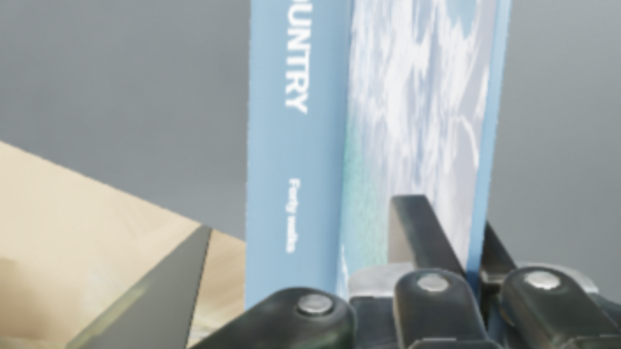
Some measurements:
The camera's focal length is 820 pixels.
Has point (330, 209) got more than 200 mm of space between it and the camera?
yes

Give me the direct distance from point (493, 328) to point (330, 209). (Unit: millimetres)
218 mm

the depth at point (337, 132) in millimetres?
339 mm

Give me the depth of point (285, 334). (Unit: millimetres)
112 mm

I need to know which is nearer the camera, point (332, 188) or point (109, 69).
point (332, 188)

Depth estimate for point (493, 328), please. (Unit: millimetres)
132 mm

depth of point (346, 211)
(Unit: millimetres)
326 mm

